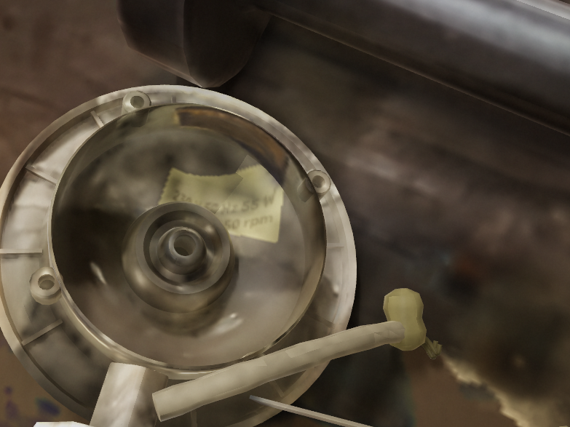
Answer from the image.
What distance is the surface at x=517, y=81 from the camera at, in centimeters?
around 19.4 centimeters
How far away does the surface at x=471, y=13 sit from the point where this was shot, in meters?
around 0.193 meters
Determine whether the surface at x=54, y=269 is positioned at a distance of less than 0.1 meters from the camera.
nope
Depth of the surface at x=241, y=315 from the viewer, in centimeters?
around 21.4 centimeters
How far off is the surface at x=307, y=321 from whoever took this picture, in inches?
around 8.5 inches
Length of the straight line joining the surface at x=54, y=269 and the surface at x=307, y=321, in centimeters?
around 8.4 centimeters
